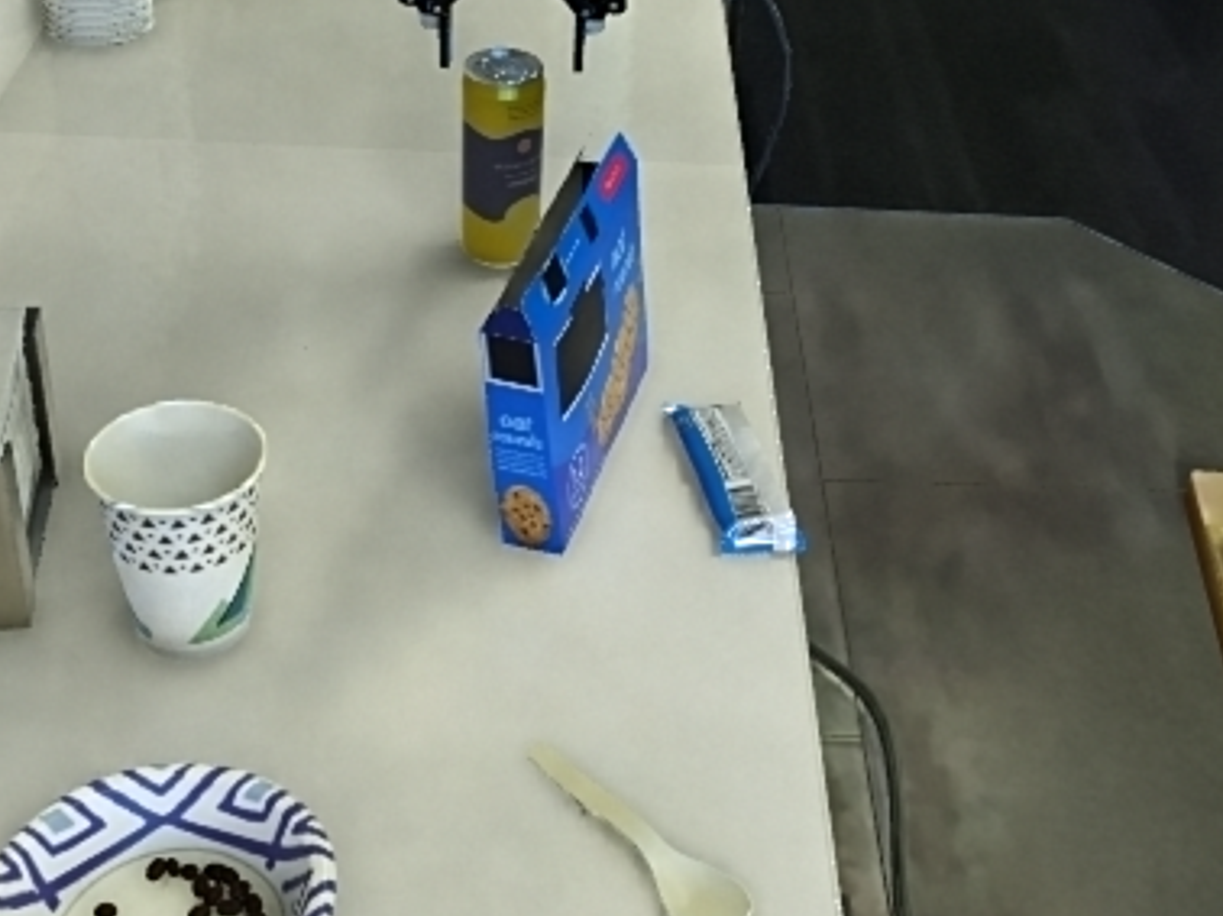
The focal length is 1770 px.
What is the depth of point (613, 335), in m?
1.057
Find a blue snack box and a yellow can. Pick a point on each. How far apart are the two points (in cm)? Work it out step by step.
Blue snack box: at (554, 441), depth ≈ 97.0 cm
Yellow can: at (486, 189), depth ≈ 121.1 cm
Difference in the image plane ≈ 16.3 cm
Depth difference = 121.1 − 97.0 = 24.1 cm
Total distance = √(difference in the image plane² + depth difference²) = √(16.3² + 24.1²) = 29.1 cm
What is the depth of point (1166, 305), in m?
2.893
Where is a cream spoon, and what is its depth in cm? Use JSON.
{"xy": [726, 901], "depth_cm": 81.1}
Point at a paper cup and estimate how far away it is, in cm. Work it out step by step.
Pixel: (198, 525)
Edge pixels: (174, 401), (174, 659)
Size in pixels = 659 − 401 = 258 px
Real size ≈ 13.2 cm
Distance from the camera = focal length × real size ÷ size in pixels = 1770 × 13.2 ÷ 258 = 90.6 cm
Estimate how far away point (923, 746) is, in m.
2.049
